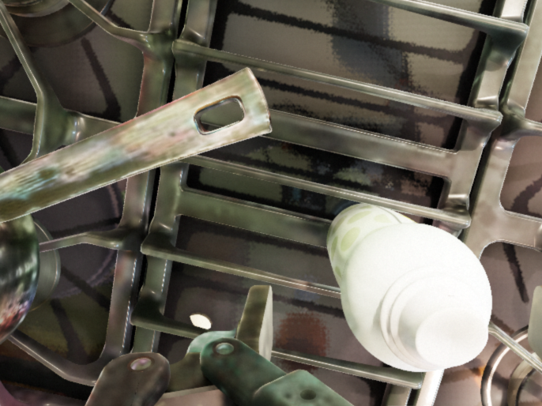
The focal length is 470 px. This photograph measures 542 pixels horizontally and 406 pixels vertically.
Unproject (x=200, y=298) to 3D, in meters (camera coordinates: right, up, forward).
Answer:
(-0.055, -0.075, 0.366)

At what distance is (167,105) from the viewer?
19.9 cm

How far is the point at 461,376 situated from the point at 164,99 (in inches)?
11.97

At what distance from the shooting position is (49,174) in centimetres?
21.4

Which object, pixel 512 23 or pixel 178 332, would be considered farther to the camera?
pixel 178 332

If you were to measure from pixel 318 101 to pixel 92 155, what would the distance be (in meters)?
0.178

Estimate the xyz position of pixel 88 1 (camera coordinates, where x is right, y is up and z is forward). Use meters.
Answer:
(-0.125, 0.137, 0.341)

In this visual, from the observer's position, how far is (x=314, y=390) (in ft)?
0.281

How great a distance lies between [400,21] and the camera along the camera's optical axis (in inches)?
12.83

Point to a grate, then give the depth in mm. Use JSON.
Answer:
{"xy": [48, 136], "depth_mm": 309}

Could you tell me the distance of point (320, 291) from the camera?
0.974 ft

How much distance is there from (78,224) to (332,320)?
208 mm

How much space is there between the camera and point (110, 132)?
20.6cm

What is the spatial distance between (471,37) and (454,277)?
24.6cm

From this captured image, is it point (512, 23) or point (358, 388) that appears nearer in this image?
point (512, 23)

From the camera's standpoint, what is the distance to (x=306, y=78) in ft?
0.929

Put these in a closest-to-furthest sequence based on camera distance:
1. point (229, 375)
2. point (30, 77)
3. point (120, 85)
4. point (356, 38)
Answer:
point (229, 375) → point (30, 77) → point (356, 38) → point (120, 85)

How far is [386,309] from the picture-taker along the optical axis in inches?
5.40
